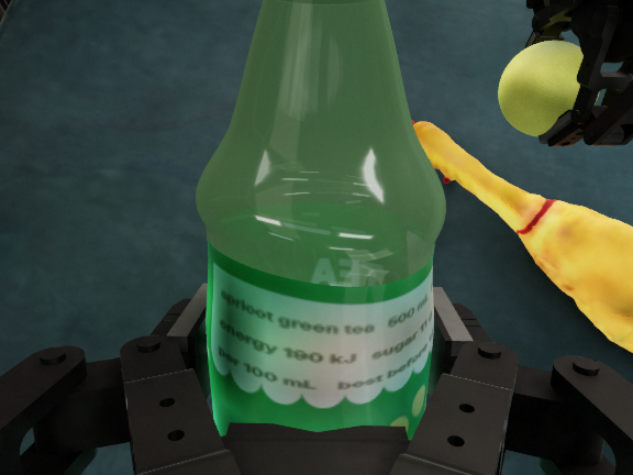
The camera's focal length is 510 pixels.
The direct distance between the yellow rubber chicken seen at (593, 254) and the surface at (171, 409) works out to 15 inches.
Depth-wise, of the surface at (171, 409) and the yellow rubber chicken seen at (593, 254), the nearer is the surface at (171, 409).
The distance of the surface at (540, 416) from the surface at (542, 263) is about 13 inches.
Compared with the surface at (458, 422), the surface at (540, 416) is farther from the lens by 1 inch.
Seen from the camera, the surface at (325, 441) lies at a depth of 3 inches.
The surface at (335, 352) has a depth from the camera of 4 inches.
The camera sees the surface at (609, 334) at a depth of 15 inches.
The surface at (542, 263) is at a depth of 16 inches.
